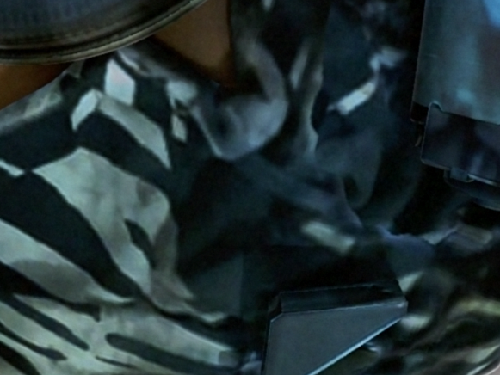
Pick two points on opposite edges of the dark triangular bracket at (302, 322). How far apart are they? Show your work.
Actual size ~ 3.5 cm
Endpoints: (282, 289), (329, 365)
Size in pixels = sqrt((329 - 282)**2 + (365 - 289)**2) = 89 px
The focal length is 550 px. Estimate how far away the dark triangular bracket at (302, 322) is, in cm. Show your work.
Distance = focal length * actual size / size in pixels = 550 * 3.5 / 89 = 21.6 cm
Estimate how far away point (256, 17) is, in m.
0.187
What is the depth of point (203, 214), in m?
0.209
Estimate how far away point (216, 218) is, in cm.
21.0
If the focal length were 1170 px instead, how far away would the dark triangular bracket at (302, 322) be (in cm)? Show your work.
Distance = focal length * actual size / size in pixels = 1170 * 3.5 / 89 = 46.0 cm
